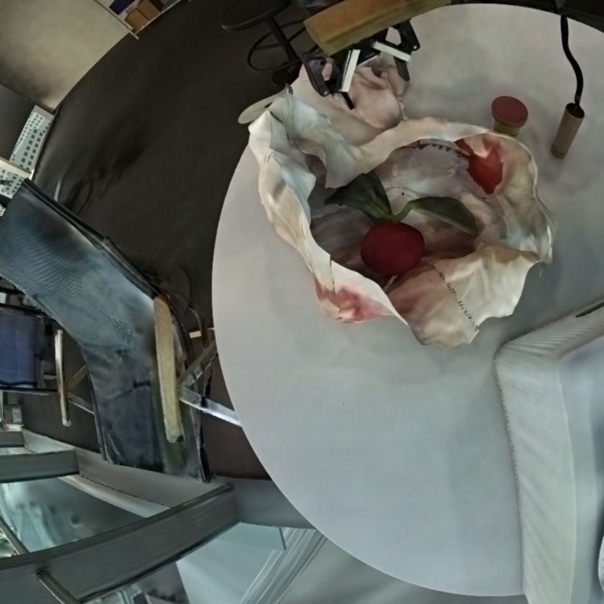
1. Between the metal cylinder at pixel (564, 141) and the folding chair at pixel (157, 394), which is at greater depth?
That's the folding chair.
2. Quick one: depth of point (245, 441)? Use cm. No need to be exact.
Approximately 124 cm.
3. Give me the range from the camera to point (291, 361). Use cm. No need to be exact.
Its depth is about 40 cm.
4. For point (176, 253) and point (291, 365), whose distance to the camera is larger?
Point (176, 253), it's more distant.
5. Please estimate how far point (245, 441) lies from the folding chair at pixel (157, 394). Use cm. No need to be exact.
It comes to 45 cm.
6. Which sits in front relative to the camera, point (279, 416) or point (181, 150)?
Point (279, 416) is closer to the camera.
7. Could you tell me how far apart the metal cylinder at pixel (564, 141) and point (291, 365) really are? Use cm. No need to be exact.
Estimated: 46 cm.
